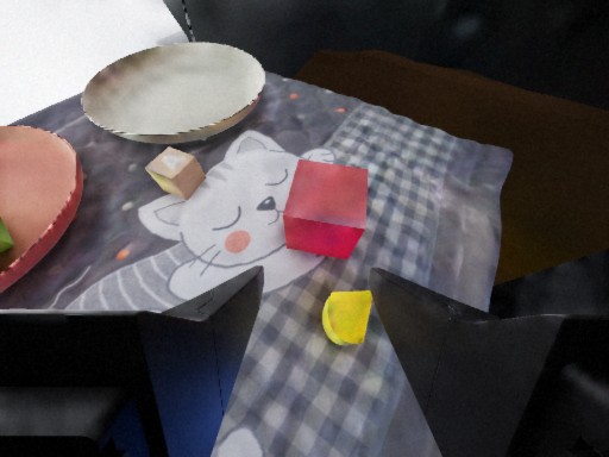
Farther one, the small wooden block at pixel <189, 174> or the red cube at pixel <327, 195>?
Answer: the small wooden block
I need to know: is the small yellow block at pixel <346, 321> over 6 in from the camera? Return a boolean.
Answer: false
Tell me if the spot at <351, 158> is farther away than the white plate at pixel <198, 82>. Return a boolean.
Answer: false
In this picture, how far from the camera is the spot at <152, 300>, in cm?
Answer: around 15.0 cm
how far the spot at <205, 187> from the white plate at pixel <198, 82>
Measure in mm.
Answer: around 190 mm
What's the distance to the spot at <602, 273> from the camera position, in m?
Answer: around 0.292 m
